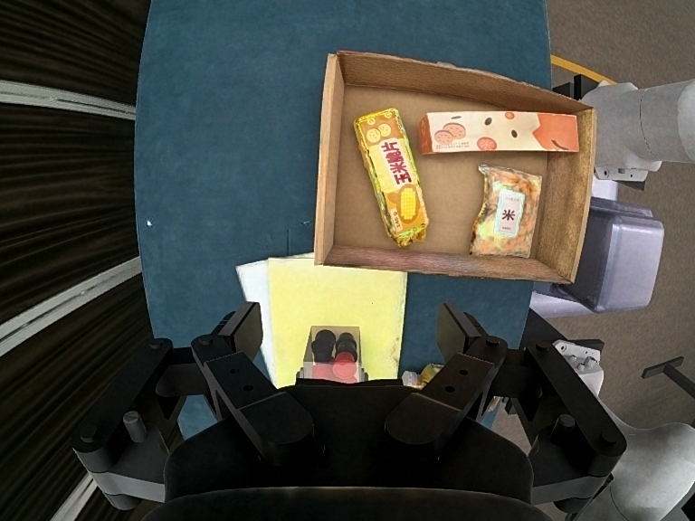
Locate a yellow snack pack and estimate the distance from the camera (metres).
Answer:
[388, 146], 0.389 metres

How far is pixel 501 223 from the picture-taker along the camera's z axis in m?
0.438

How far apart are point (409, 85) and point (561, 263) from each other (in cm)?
34.0

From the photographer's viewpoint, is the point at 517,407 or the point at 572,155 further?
the point at 572,155

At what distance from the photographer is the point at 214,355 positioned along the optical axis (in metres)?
0.094

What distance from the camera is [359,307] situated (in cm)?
49.6

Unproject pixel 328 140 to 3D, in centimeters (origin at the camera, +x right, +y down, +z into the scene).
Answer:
(-2.1, -13.2, 33.3)

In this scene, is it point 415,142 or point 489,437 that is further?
point 415,142

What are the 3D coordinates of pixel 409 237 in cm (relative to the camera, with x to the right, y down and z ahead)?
(8.6, -3.2, 43.5)

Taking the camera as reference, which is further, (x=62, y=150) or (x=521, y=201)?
(x=62, y=150)

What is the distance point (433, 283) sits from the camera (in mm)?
494

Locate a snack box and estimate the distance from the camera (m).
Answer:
[556,134], 0.343 m

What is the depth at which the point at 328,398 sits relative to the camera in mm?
78

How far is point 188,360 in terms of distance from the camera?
98mm

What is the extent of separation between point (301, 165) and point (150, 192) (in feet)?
0.871

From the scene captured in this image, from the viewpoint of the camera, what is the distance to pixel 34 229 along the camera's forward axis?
45.5 centimetres

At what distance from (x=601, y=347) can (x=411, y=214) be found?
1.749ft

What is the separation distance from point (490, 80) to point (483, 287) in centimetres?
32.4

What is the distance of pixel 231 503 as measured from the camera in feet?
0.081
